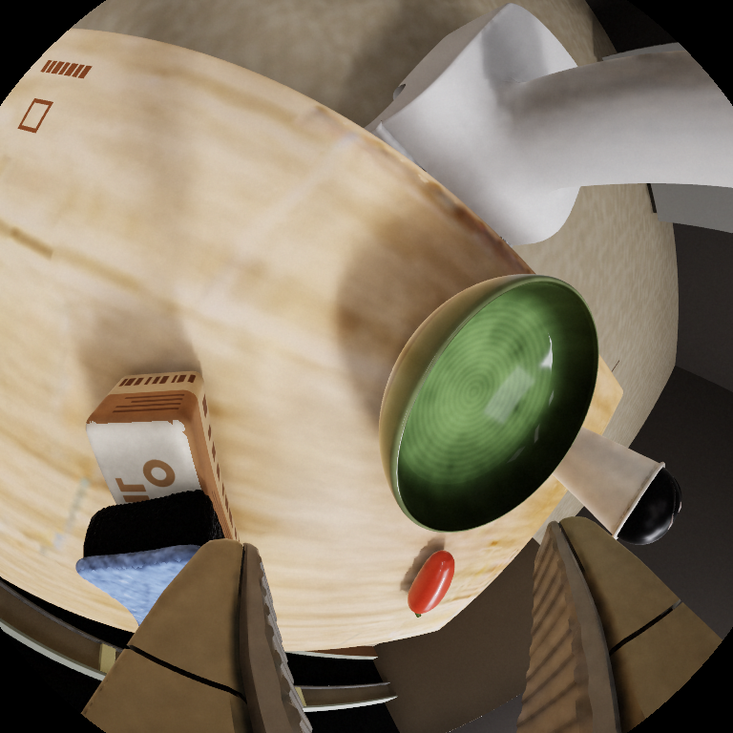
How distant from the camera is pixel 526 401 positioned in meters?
0.243

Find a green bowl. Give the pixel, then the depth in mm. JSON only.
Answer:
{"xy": [504, 400], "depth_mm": 241}

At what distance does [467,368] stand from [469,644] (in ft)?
6.328

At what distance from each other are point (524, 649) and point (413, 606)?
1599 mm

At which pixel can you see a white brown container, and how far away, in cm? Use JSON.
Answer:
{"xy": [132, 448], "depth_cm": 10.7}

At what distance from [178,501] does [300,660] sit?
1.660 meters

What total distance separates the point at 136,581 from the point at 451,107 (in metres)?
0.555

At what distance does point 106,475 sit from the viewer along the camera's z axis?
10.5 cm

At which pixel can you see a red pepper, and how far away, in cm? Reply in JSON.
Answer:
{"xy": [423, 598], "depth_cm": 29.9}

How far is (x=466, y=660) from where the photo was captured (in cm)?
111.6

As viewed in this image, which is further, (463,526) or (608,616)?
(463,526)

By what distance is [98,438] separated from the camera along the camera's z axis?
10.0 cm

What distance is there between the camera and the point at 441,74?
28.8 cm

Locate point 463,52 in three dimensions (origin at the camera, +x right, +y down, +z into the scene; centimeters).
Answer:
(14.5, -47.1, 27.5)

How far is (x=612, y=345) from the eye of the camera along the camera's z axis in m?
1.155

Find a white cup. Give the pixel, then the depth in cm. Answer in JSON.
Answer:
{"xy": [619, 481], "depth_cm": 20.9}

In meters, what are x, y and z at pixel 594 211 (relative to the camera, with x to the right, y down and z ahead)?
(0.860, -0.586, 0.845)

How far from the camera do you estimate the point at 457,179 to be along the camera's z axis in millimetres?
423

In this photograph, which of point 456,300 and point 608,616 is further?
point 456,300

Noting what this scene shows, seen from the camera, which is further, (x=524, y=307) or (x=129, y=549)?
(x=524, y=307)

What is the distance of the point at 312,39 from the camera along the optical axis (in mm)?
406
